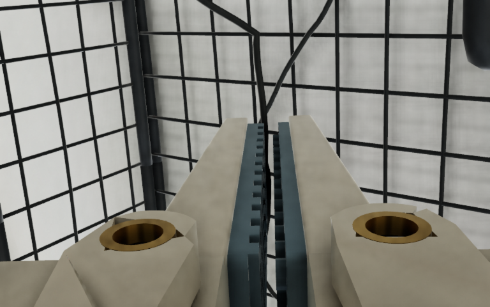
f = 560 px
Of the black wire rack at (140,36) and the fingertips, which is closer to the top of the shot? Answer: the black wire rack at (140,36)
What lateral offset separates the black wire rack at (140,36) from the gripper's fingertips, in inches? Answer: left: 1.6 inches
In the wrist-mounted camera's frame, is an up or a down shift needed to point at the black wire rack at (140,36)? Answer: up
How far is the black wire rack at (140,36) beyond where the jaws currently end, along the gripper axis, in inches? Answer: 2.8 inches
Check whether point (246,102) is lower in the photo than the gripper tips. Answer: no
